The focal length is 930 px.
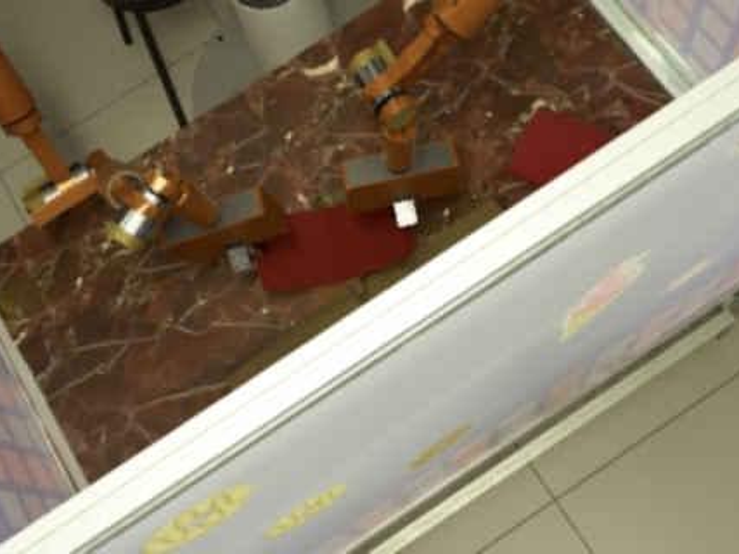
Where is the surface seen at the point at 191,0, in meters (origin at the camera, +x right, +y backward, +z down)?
(-0.497, -2.588, -0.769)

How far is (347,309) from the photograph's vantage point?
4.730 feet

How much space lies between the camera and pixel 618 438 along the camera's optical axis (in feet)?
6.780

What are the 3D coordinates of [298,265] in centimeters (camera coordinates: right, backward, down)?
(-11.0, -144.3, -1.7)

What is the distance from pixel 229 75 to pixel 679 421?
1.272 metres

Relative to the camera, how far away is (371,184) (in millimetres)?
1242

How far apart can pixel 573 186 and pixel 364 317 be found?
16.5cm

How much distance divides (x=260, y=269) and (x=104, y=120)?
1.285 m

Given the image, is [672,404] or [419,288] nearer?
[419,288]

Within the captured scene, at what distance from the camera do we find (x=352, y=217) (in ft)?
4.794

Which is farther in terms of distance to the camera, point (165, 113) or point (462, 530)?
point (165, 113)

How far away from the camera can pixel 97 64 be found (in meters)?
2.565

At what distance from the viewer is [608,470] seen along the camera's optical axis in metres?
2.049

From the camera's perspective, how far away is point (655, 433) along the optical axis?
2.059 metres

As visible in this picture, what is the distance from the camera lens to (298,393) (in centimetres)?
60.1

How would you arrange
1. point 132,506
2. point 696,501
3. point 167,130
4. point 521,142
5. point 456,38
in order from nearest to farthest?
point 132,506 < point 456,38 < point 521,142 < point 696,501 < point 167,130

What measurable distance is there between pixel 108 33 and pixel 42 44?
193 millimetres

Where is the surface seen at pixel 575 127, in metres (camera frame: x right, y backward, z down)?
(0.331, -1.491, -0.241)

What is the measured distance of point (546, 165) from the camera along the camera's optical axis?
1.477 m

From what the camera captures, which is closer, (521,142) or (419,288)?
(419,288)

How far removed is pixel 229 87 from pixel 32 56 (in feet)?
2.741

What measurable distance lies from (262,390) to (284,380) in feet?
0.053

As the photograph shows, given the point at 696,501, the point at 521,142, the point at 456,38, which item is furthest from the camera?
the point at 696,501
